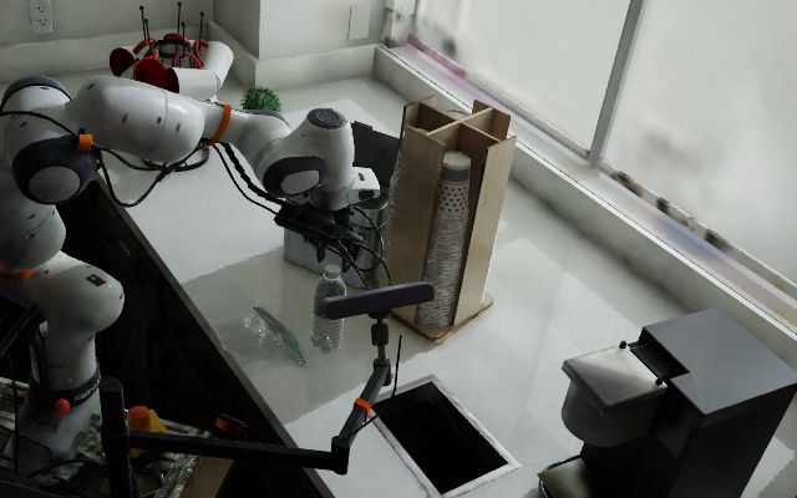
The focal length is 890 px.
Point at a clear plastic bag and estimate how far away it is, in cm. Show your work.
Pixel: (267, 344)
Edges: (215, 330), (293, 335)
Size in the image = √((293 - 215)² + (335 - 330)²) = 78 px
Real size ≈ 16.3 cm
Distance = focal length × real size / size in the image = 890 × 16.3 / 78 = 186.0 cm
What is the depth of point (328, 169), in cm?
153.1
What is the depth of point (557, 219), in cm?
239.9
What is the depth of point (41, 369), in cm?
155.2
